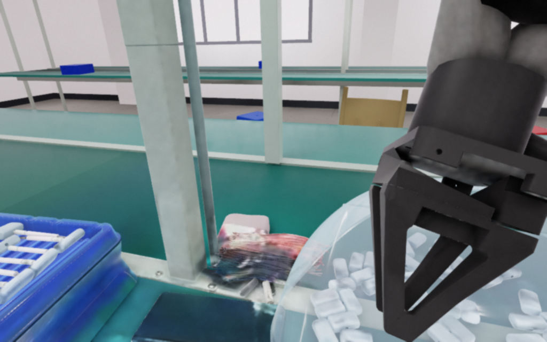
What's the camera depth reading for the white cap at <528, 297>?
37.2 cm

Quick sanity check: pixel <434, 144> more than 5 cm out from the camera?
yes

Measure how far pixel <456, 247> and the white cap at <528, 297> are from each other.
29.4 cm

At what distance from the camera does pixel <261, 2> appear?
67.5 cm

